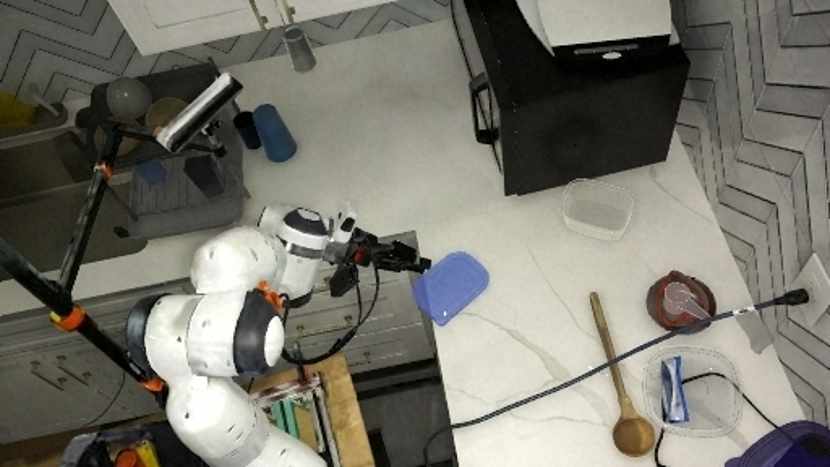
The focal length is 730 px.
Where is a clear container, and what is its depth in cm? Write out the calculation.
Position in the image: (714, 412)
Edge pixels: (643, 390), (742, 390)
Apparent size = 742 - 643 = 99 px
Physical size ≈ 17.1 cm
Distance = focal length · physical size / apparent size = 730 · 17.1 / 99 = 126.1 cm
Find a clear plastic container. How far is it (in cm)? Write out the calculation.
Position in the image: (592, 200)
Edge pixels: (561, 199), (633, 219)
Apparent size = √((633 - 561)² + (219 - 199)²) = 75 px
Physical size ≈ 15.6 cm
Distance = focal length · physical size / apparent size = 730 · 15.6 / 75 = 151.8 cm
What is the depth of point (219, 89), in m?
1.262
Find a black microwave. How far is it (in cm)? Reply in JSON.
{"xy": [618, 101], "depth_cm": 141.2}
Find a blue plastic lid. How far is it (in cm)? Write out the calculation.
Position in the image: (436, 289)
Edge pixels: (424, 311), (476, 259)
Apparent size = √((476 - 424)² + (311 - 259)²) = 74 px
Physical size ≈ 16.1 cm
Distance = focal length · physical size / apparent size = 730 · 16.1 / 74 = 158.8 cm
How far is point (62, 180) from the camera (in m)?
2.147
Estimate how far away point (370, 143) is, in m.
1.793
